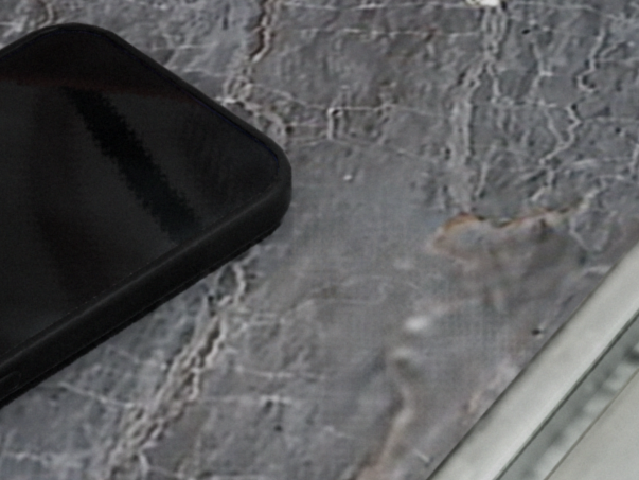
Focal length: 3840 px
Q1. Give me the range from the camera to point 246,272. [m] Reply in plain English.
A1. The z-distance from the camera to point 246,272 is 0.772 meters.

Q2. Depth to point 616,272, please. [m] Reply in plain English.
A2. The camera depth at point 616,272 is 0.767 meters.

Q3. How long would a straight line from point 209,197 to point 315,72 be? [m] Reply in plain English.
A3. The distance from point 209,197 to point 315,72 is 0.056 meters.

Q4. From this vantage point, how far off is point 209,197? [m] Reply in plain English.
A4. The distance between the lens and point 209,197 is 0.774 meters.

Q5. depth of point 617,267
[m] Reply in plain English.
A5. Judging by eye, point 617,267 is 0.768 meters from the camera.

